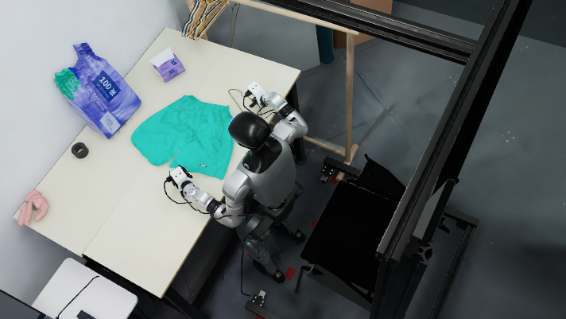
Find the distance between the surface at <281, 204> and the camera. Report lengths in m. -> 2.06 m
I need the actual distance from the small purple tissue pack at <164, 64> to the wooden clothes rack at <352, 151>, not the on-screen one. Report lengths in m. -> 1.21 m
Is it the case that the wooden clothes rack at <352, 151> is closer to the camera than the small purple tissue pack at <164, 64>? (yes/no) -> no
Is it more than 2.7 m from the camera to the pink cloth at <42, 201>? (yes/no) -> no
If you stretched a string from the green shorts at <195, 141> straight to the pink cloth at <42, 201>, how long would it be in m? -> 0.69 m
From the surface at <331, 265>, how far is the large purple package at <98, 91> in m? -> 1.27 m
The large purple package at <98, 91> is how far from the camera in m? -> 2.19 m
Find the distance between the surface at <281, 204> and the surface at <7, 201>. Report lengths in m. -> 1.16 m
